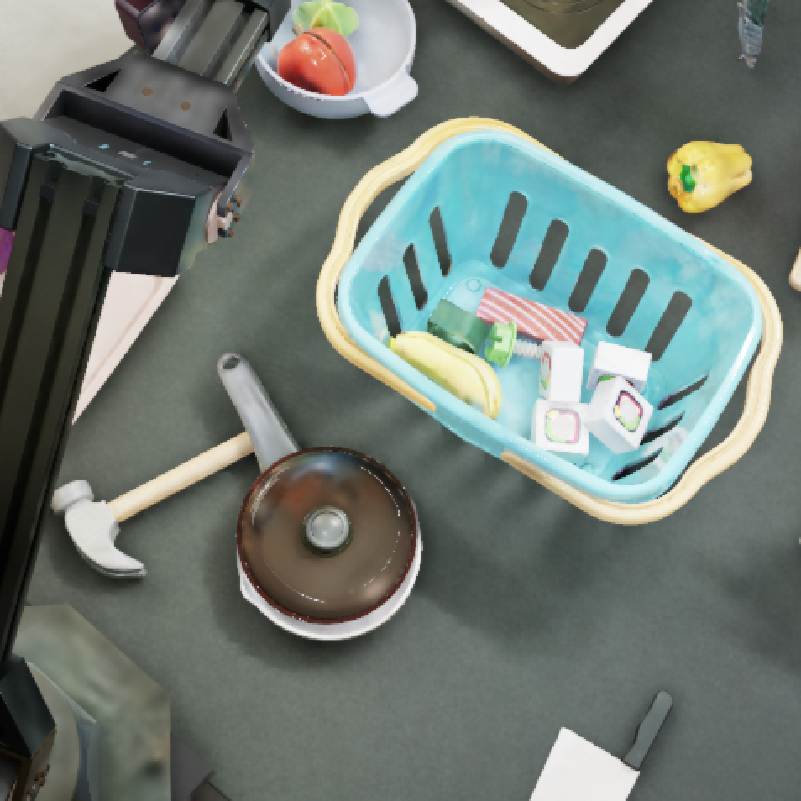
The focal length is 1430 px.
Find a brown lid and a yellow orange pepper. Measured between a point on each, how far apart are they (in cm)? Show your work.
Brown lid: pixel (323, 509), depth ≈ 88.7 cm
Yellow orange pepper: pixel (716, 168), depth ≈ 101.6 cm
Offset across the image ≈ 35.1 cm
Depth offset = 101.6 - 88.7 = 12.9 cm
Total distance = sqrt(offset across the image^2 + depth offset^2) = sqrt(35.1^2 + 12.9^2) = 37.4 cm
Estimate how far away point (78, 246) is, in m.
0.626
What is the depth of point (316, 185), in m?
1.033
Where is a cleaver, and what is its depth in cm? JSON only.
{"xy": [580, 759], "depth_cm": 90.6}
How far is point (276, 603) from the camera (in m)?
0.891
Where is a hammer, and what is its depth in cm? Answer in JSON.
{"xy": [76, 497], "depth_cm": 91.1}
